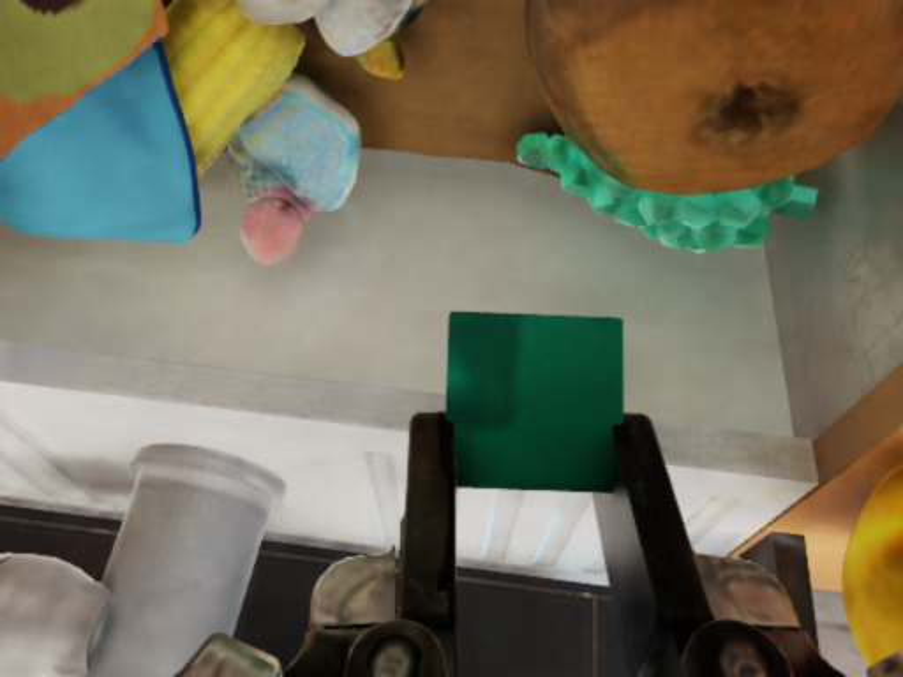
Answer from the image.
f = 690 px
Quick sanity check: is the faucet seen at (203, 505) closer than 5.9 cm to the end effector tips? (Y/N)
N

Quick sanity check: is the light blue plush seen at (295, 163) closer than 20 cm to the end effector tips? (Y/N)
Y

